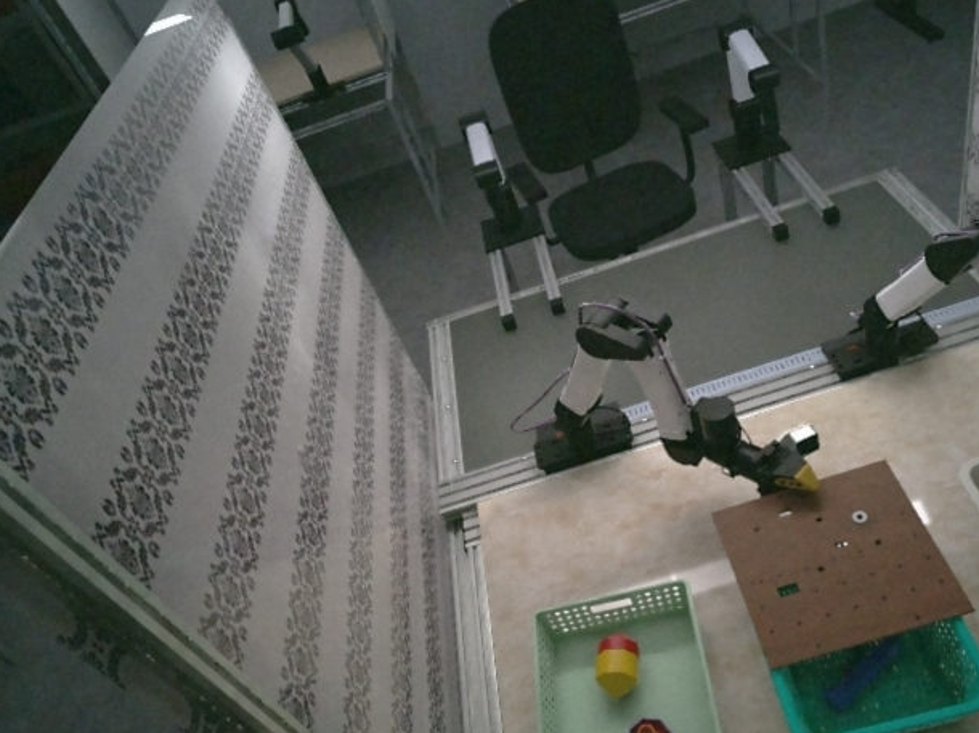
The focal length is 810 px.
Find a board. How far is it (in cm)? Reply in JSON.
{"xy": [824, 618], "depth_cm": 112.0}
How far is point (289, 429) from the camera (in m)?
1.02
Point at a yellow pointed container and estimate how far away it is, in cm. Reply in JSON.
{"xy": [613, 679], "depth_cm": 120.9}
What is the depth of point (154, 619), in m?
0.60
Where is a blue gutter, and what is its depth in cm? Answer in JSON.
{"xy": [886, 652], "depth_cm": 114.7}
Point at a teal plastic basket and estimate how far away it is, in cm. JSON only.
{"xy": [796, 695], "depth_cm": 116.1}
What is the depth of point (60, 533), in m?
0.53
